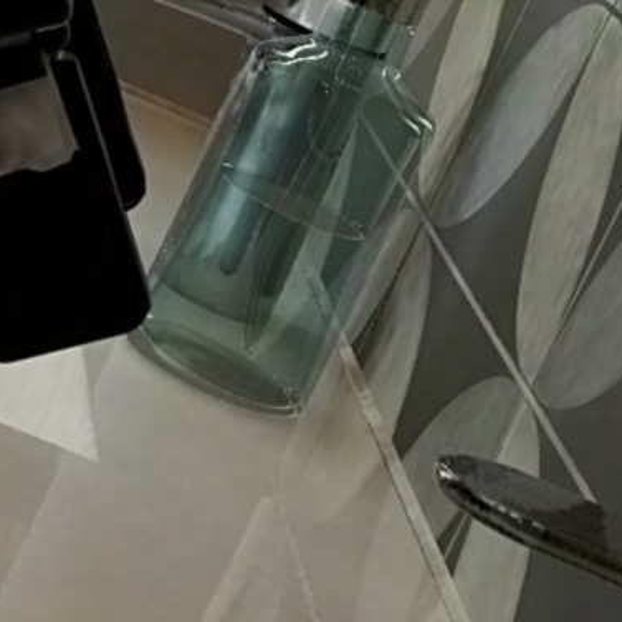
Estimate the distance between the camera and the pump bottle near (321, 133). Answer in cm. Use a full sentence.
From the lens, the pump bottle near (321, 133) is about 107.9 cm away.
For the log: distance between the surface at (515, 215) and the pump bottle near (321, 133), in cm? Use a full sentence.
The segment joining the surface at (515, 215) and the pump bottle near (321, 133) has a length of 7.9 cm.
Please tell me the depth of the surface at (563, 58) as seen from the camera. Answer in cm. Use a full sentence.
The camera depth at the surface at (563, 58) is 113.3 cm.
